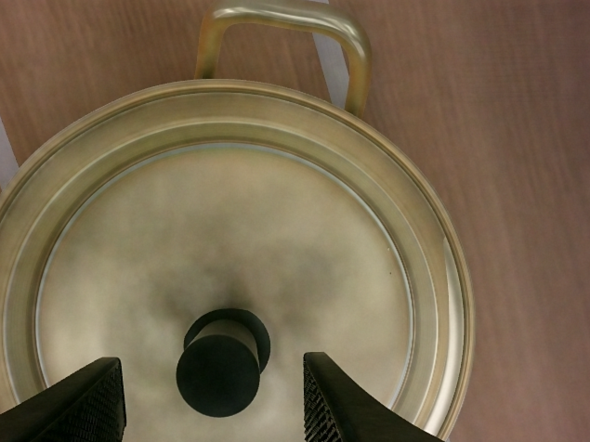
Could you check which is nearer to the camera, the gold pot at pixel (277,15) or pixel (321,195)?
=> The gold pot at pixel (277,15)
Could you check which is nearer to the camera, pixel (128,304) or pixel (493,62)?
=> Pixel (128,304)
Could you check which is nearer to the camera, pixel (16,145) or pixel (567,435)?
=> Pixel (16,145)
